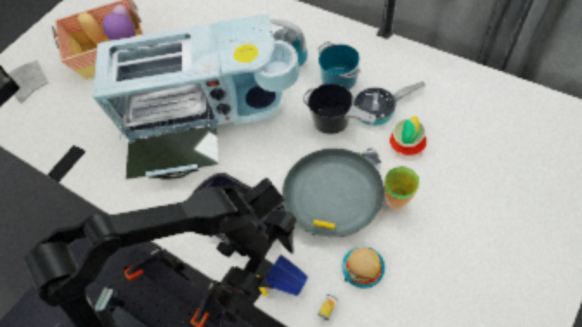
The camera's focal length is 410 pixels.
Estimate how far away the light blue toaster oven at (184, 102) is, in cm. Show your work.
Real size ~ 49.4 cm
Edge pixels: (107, 116), (296, 82)
Apparent size = sqrt((296 - 107)**2 + (116 - 82)**2) = 192 px
Distance = focal length * real size / apparent size = 410 * 49.4 / 192 = 105.5 cm
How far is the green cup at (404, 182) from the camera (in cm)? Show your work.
Real size ~ 7.9 cm
Edge pixels: (384, 182), (419, 182)
Apparent size = 419 - 384 = 35 px
Distance = focal length * real size / apparent size = 410 * 7.9 / 35 = 92.5 cm
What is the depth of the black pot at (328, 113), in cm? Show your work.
Real size ~ 12.8 cm
Edge pixels: (332, 83), (345, 129)
Apparent size = sqrt((345 - 332)**2 + (129 - 83)**2) = 48 px
Distance = focal length * real size / apparent size = 410 * 12.8 / 48 = 109.3 cm
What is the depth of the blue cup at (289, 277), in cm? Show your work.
Real size ~ 7.8 cm
Edge pixels: (272, 268), (302, 285)
Apparent size = sqrt((302 - 272)**2 + (285 - 268)**2) = 34 px
Distance = focal length * real size / apparent size = 410 * 7.8 / 34 = 94.1 cm
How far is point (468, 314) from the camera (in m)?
0.897
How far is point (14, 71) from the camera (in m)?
1.338
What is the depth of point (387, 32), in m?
1.261
